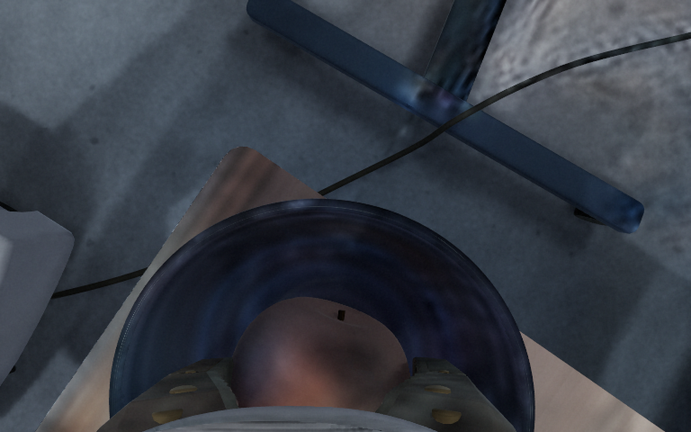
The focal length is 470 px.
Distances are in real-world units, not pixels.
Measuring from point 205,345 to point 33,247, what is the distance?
1.464 ft

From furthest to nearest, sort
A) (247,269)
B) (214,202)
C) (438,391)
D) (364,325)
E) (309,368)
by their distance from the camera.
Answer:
(214,202), (247,269), (364,325), (309,368), (438,391)

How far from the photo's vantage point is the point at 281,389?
0.521 ft

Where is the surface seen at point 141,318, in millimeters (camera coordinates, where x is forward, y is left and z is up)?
(164, 71, -35)

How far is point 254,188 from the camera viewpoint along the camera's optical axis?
0.236m

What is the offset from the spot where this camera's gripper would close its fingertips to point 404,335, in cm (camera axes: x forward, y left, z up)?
(3.5, -3.7, 1.2)

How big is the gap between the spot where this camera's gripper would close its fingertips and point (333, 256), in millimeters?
57

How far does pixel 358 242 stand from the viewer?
0.683 ft

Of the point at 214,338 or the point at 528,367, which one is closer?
the point at 528,367

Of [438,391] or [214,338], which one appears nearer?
[438,391]

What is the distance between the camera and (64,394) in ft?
0.780

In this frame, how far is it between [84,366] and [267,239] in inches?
4.88

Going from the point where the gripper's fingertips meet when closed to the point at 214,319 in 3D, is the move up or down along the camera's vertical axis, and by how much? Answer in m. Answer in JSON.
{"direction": "up", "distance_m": 0.022}

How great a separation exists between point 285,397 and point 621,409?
0.183 metres

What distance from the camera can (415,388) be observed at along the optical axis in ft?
0.400

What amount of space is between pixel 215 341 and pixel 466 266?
0.401 ft

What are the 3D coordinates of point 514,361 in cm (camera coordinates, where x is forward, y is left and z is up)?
(16.6, -5.9, -5.1)

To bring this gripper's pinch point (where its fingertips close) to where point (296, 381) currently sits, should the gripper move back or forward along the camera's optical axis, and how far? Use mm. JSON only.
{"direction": "back", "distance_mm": 34}

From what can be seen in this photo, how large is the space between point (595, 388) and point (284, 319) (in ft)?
0.555

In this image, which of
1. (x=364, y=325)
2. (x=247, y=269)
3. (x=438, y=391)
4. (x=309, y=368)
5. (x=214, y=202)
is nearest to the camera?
(x=438, y=391)

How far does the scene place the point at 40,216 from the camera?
59.7 cm

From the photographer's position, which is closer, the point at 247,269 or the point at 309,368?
the point at 309,368

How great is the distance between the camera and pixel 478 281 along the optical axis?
0.530 ft

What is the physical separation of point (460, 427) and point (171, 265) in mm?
106

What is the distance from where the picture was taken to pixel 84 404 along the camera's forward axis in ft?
0.780

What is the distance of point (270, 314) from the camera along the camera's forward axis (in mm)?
181

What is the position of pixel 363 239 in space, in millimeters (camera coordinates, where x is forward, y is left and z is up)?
(204, -8, -10)
